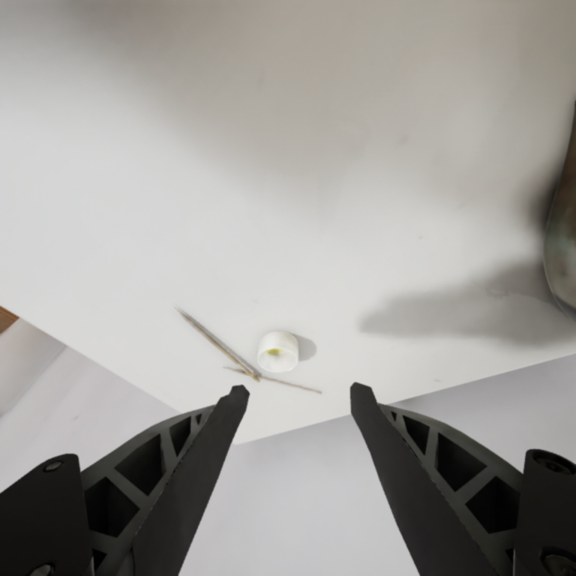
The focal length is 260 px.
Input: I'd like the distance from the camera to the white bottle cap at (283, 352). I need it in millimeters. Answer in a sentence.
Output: The camera sees the white bottle cap at (283, 352) at a depth of 212 mm.
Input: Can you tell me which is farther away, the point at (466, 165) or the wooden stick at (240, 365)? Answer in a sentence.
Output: Ranking the point at (466, 165) and the wooden stick at (240, 365) by depth, the farther comes out as the wooden stick at (240, 365).
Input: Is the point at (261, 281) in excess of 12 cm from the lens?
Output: yep
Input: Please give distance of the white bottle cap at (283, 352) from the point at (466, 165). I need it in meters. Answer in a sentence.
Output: Going straight from the white bottle cap at (283, 352) to the point at (466, 165) covers 0.170 m.
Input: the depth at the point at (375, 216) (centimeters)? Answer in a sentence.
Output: The estimated depth of the point at (375, 216) from the camera is 14.2 cm.
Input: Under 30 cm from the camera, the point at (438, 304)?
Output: yep
